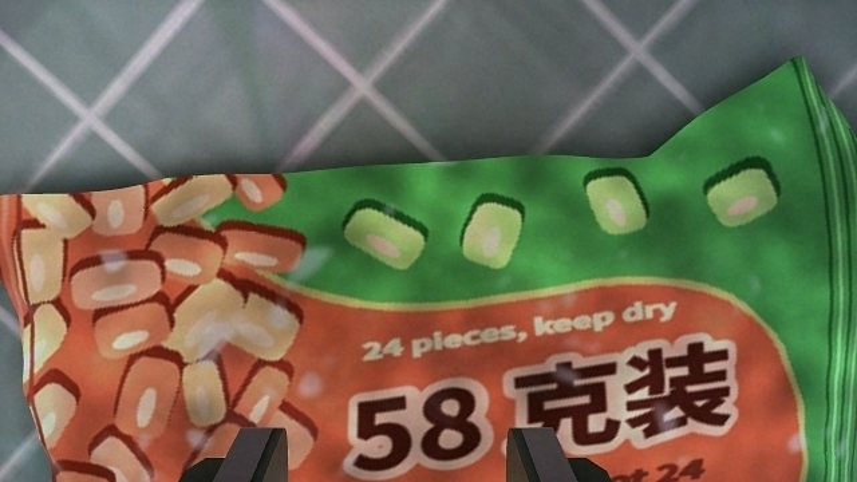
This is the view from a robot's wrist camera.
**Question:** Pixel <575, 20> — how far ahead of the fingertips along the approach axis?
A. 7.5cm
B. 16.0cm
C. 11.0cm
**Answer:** A.

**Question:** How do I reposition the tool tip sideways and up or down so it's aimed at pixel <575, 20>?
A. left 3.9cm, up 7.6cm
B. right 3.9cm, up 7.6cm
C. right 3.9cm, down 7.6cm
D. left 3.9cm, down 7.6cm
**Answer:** B.

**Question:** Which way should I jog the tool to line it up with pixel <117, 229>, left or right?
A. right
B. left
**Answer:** B.

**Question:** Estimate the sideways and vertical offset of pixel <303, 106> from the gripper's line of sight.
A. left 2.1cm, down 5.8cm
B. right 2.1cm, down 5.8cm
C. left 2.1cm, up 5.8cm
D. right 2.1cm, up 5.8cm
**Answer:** C.

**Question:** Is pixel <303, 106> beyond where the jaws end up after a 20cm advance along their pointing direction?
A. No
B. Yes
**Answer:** A.

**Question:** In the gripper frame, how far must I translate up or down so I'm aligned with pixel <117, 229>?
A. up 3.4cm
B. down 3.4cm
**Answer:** A.

